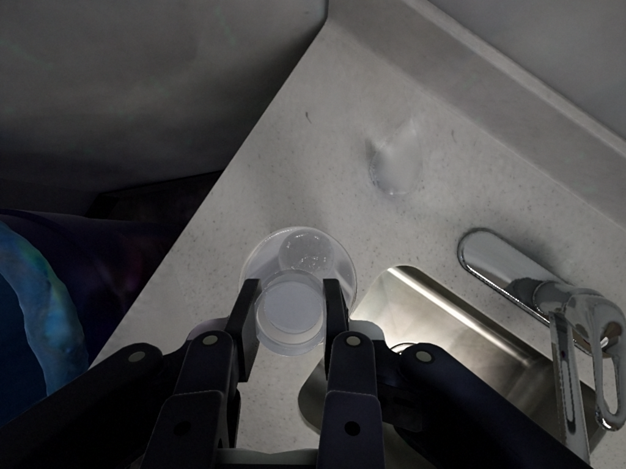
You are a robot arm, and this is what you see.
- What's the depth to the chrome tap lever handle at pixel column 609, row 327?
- Measured from the camera, the chrome tap lever handle at pixel column 609, row 327 is 30.1 cm away.
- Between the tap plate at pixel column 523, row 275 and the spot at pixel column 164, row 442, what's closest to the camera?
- Of the spot at pixel column 164, row 442 and the tap plate at pixel column 523, row 275, the one nearer the lens is the spot at pixel column 164, row 442.
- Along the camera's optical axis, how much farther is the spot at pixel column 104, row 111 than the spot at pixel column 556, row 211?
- The camera's distance to the spot at pixel column 104, row 111 is greater than its distance to the spot at pixel column 556, row 211 by 14.1 cm.
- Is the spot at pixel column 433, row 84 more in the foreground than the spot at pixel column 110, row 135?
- Yes
